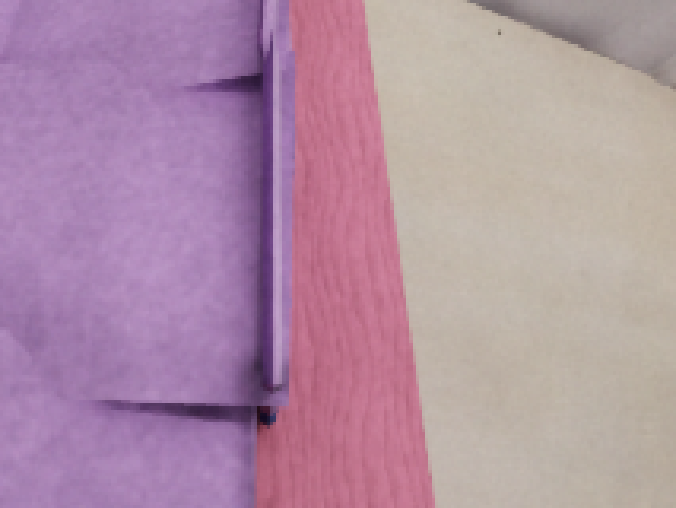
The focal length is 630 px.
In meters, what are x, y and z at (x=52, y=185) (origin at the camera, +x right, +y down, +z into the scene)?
(-0.067, -0.016, 0.134)

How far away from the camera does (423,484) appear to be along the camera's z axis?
188mm

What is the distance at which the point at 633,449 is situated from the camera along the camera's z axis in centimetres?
41.4

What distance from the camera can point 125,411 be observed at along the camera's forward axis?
12.4cm

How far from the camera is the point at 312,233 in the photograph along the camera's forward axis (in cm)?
20.1

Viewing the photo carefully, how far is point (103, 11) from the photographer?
0.16 meters

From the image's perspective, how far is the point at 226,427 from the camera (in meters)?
0.13

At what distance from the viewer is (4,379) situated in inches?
4.64

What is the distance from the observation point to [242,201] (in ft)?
0.44

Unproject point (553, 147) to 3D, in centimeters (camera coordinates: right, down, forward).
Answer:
(14.9, -8.3, 50.7)

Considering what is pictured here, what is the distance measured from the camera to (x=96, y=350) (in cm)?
12.2
